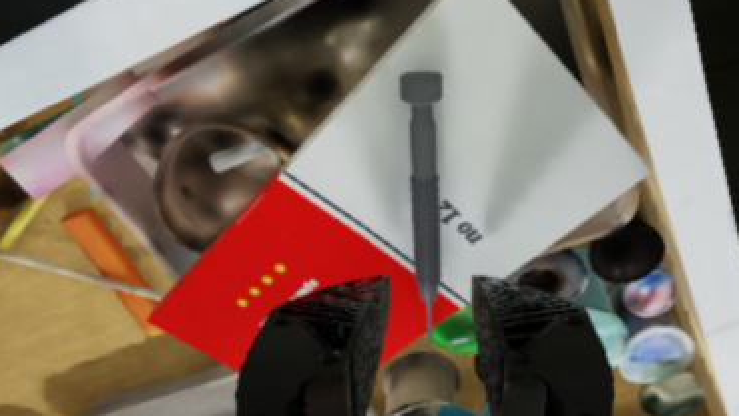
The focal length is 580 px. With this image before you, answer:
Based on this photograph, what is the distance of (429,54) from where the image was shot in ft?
0.568

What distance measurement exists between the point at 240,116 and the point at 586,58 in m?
0.121

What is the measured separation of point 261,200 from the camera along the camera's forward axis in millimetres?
205

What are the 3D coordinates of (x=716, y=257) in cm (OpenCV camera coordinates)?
(12.2, 1.8, 19.2)

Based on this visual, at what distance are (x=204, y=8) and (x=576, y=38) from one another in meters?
0.117

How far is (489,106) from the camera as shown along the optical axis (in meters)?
0.179

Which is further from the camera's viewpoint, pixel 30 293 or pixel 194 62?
pixel 30 293

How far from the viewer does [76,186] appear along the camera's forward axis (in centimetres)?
27.9

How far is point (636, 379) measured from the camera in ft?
0.842

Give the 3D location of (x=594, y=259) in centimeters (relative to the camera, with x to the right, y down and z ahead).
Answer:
(9.1, 2.1, 22.4)

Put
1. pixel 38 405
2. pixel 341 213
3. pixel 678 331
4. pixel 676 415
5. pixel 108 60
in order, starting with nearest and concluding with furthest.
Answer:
pixel 108 60 < pixel 341 213 < pixel 678 331 < pixel 676 415 < pixel 38 405

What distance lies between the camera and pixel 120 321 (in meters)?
0.322

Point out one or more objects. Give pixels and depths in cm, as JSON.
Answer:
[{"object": "orange stick", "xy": [110, 261], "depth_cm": 28.8}, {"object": "small metallic cylinder", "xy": [415, 387], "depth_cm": 30.0}]

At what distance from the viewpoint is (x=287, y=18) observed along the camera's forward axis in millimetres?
199

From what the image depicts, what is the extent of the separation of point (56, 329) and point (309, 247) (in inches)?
7.43

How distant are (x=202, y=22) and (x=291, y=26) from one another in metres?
0.067

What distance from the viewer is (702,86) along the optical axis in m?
0.161

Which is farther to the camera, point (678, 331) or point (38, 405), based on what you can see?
point (38, 405)
